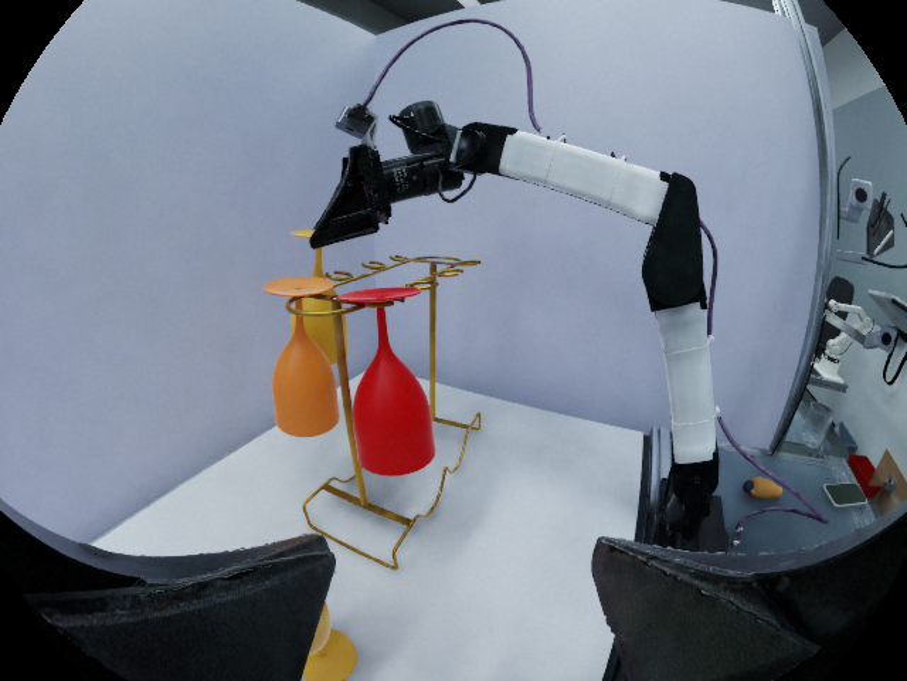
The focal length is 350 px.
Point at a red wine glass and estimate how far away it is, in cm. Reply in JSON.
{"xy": [389, 450], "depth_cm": 29.9}
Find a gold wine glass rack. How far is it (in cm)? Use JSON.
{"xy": [337, 312], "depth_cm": 27.7}
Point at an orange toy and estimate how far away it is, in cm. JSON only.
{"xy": [757, 483], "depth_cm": 40.3}
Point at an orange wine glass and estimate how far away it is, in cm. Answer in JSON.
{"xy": [308, 397], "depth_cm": 34.4}
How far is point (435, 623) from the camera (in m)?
0.30
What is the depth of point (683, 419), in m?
0.33
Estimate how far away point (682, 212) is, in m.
0.25
